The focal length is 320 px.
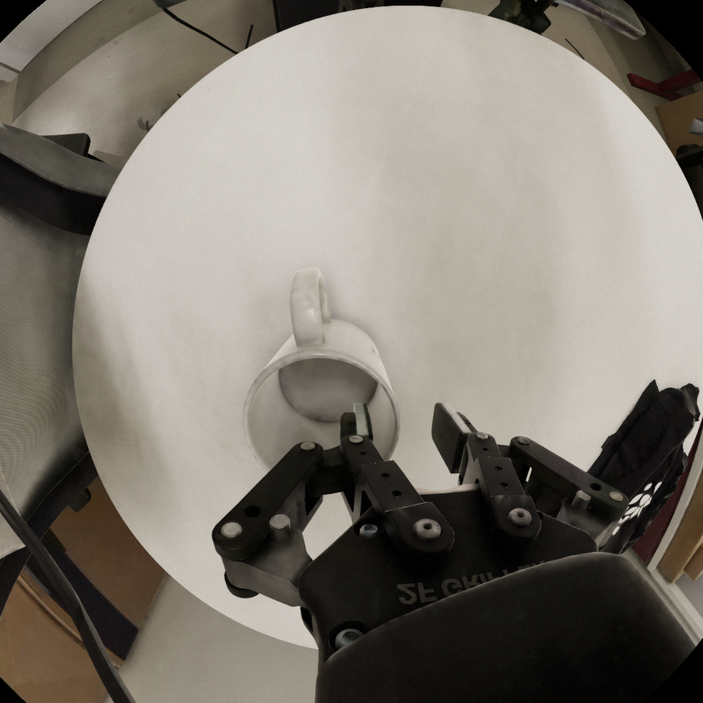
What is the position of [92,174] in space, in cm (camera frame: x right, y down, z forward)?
(-28.4, -20.2, 23.1)

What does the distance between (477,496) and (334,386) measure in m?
0.166

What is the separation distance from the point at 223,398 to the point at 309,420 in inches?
3.00

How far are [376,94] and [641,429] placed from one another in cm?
45.5

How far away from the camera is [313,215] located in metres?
0.220

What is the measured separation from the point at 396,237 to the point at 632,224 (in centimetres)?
27.1

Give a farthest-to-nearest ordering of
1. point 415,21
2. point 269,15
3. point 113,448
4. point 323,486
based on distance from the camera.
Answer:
point 269,15 > point 113,448 > point 415,21 > point 323,486

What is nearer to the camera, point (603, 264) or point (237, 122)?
point (237, 122)

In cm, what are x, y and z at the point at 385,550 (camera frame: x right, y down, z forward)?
(0.9, 4.9, 6.8)

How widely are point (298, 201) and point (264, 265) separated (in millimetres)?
55

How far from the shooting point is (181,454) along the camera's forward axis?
261 millimetres

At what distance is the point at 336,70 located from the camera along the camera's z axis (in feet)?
0.620

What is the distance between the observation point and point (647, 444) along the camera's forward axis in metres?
0.259

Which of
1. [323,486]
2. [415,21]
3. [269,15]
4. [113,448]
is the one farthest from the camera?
[269,15]

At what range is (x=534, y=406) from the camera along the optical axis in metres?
0.266

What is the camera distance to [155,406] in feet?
0.816

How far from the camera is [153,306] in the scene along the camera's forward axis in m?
0.228

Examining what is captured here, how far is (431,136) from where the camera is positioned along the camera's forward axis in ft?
0.680

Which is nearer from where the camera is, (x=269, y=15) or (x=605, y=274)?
(x=605, y=274)

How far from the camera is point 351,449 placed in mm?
113

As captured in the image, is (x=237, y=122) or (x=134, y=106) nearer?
(x=237, y=122)

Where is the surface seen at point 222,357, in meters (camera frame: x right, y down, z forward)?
(-0.104, 0.004, 0.241)

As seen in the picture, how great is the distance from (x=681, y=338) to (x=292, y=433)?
0.493m
